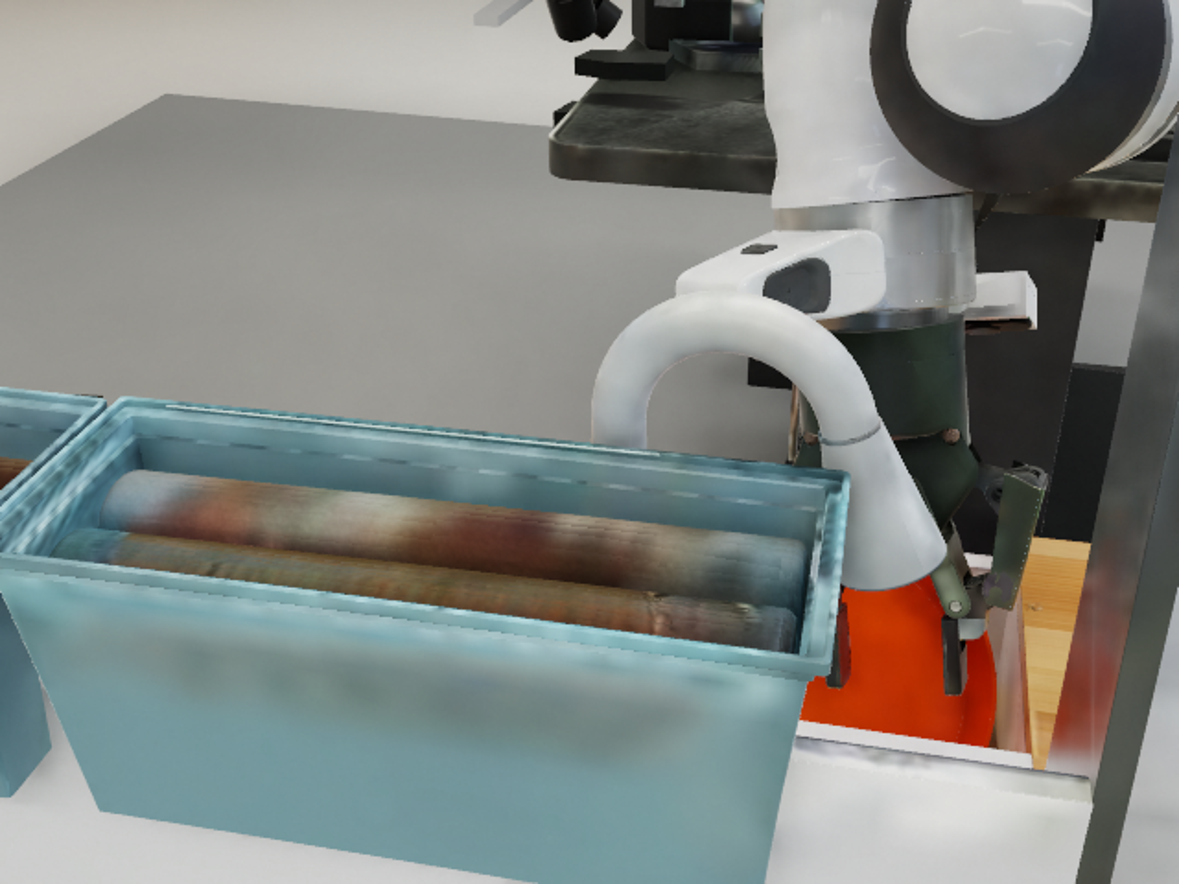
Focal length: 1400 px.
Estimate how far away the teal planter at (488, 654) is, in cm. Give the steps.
Actual size ≈ 24.8 cm
Edges: (5, 602), (806, 689)
Apparent size = √((806 - 5)² + (689 - 602)²) = 806 px
Depth = focal length · actual size / apparent size = 1400 · 24.8 / 806 = 43.1 cm
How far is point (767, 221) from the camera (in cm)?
256.7
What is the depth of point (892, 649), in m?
0.708
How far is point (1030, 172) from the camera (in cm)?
48.1
